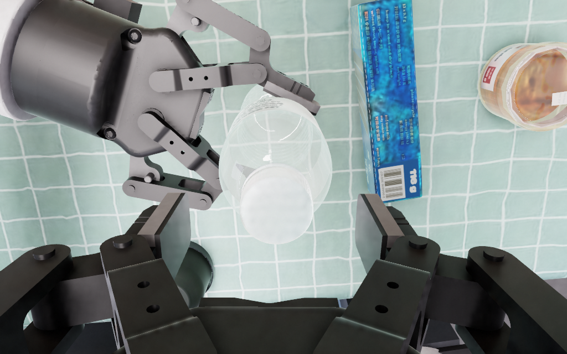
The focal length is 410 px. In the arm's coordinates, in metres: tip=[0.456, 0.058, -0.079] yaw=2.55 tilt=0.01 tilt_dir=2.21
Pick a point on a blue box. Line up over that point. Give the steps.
Blue box: pixel (375, 56)
Where the gripper would land: (273, 210)
Offset right in the image ~ 0.096 m
Offset up in the image ~ 0.047 m
Image right, in the arm's axes = (cos(yaw), sin(yaw)) = (cos(2.55), sin(2.55)) = (-0.830, 0.558)
Image up, in the arm's axes = (-sin(yaw), cos(yaw)) = (-0.558, -0.830)
Move = offset right * image right + offset up * image up = 0.096 * (-0.830, 0.558) + 0.047 * (-0.558, -0.830) = (-0.106, 0.015) m
Target = tip + move = (0.456, 0.058) + (-0.106, 0.015) = (0.350, 0.073) m
Distance to move = sqrt((-0.106)**2 + 0.015**2) = 0.107 m
Lined up before the move (within 0.02 m)? 0.107 >= 0.02, so no
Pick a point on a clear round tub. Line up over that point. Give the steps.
Clear round tub: pixel (489, 97)
Where the gripper would land: (273, 210)
Offset right in the image ~ 0.225 m
Offset up in the image ~ 0.006 m
Image right, in the arm's axes = (cos(yaw), sin(yaw)) = (cos(2.55), sin(2.55)) = (-0.830, 0.558)
Image up, in the arm's axes = (-sin(yaw), cos(yaw)) = (-0.558, -0.830)
Move = offset right * image right + offset up * image up = 0.225 * (-0.830, 0.558) + 0.006 * (-0.558, -0.830) = (-0.190, 0.121) m
Target = tip + move = (0.456, 0.058) + (-0.190, 0.121) = (0.266, 0.179) m
Distance to move = sqrt((-0.190)**2 + 0.121**2) = 0.225 m
Lined up before the move (within 0.02 m)? 0.225 >= 0.02, so no
